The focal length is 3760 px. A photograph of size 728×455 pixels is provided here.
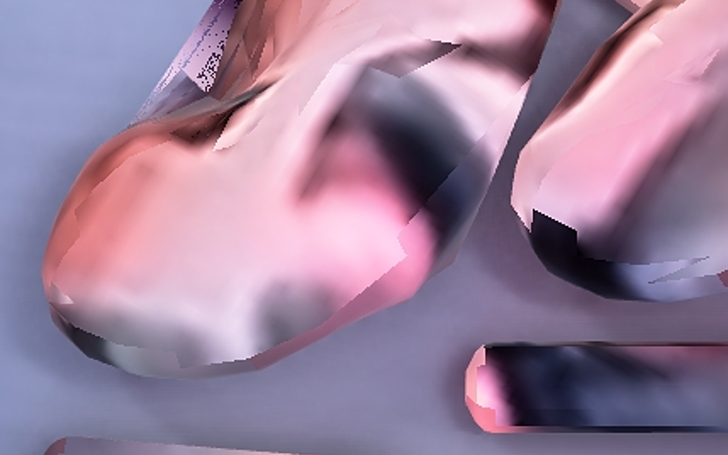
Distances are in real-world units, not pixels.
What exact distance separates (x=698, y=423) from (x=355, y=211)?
0.063m

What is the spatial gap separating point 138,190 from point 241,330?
2.6 cm

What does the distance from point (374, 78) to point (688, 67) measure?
0.045 m

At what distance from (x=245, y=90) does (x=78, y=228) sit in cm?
3.3

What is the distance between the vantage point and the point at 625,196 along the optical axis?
509mm

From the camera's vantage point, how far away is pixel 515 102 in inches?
20.41

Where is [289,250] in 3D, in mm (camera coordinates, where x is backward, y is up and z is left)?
(-505, -3, 10)

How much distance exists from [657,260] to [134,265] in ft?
0.232

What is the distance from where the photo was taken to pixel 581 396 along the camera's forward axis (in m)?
0.528

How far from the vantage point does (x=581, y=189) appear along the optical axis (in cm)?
51.2

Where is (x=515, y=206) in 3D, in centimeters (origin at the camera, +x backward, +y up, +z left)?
(-52.4, 0.3, -2.1)

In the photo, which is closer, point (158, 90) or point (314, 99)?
point (314, 99)

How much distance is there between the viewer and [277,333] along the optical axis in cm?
50.5

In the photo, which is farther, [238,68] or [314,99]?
[238,68]

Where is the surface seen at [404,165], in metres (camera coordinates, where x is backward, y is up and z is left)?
(-0.506, 0.008, -0.005)

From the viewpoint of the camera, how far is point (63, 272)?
51.5 cm

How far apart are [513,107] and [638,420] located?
0.049 m

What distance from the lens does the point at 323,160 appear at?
0.504m

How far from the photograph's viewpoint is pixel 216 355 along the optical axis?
0.506 meters

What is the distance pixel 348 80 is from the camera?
506mm
